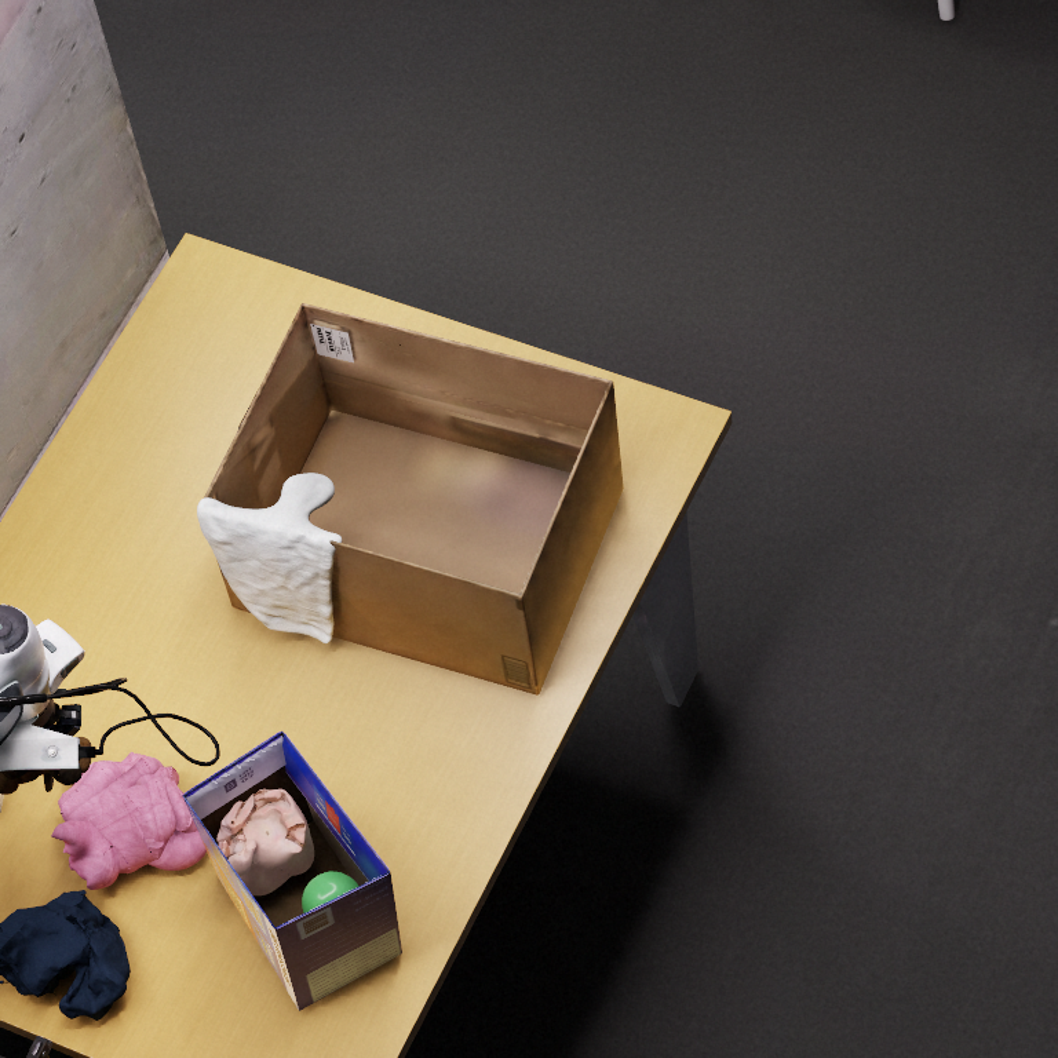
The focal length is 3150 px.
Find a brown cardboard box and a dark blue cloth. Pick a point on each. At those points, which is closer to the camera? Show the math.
Brown cardboard box: at (430, 466), depth ≈ 455.9 cm
Dark blue cloth: at (54, 927), depth ≈ 411.0 cm
Depths: 411.0 < 455.9
Closer: dark blue cloth
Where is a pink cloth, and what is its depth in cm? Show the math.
Position in the image: (143, 803)
Edge pixels: (107, 760), (135, 870)
Size in pixels = √((135 - 107)² + (870 - 760)²) = 114 px
Real size ≈ 15.2 cm
Depth = focal length × real size / size in pixels = 3150 × 15.2 / 114 = 420.0 cm
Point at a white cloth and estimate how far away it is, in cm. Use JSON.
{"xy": [266, 537], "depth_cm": 421.4}
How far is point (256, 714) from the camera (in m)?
4.36
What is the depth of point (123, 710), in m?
4.38
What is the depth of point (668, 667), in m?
5.02
